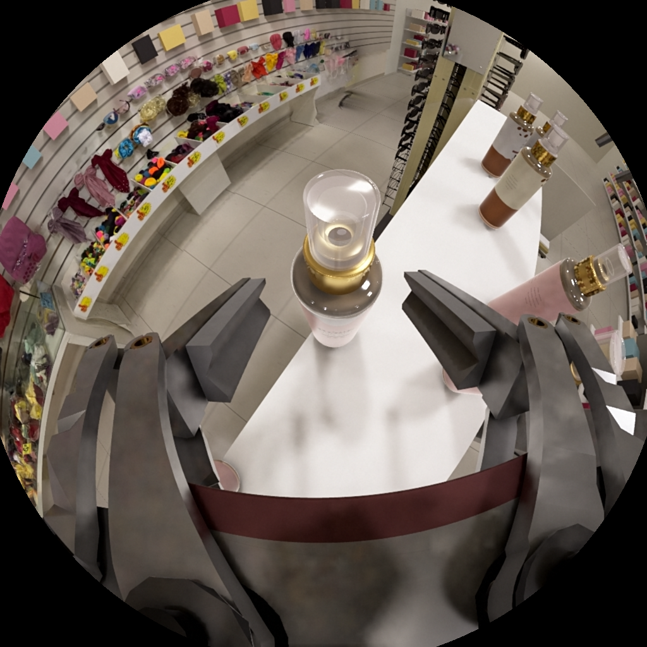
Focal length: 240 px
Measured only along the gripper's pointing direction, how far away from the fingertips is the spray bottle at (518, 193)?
Roughly 96 mm.
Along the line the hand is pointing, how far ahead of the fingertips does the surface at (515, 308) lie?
37 mm.
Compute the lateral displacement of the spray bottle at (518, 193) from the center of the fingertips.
Approximately 204 mm right.
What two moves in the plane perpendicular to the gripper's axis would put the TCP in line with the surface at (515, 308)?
Shift 164 mm right and 23 mm down.
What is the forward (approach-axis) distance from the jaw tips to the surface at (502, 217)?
130 mm more.
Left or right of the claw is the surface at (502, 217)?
Hmm, right.
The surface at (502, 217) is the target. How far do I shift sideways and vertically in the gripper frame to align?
You'd move 211 mm right and 60 mm up.
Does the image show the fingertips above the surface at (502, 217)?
No.
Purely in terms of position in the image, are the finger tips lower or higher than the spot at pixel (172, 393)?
In the image, the finger tips appear higher than the spot at pixel (172, 393).
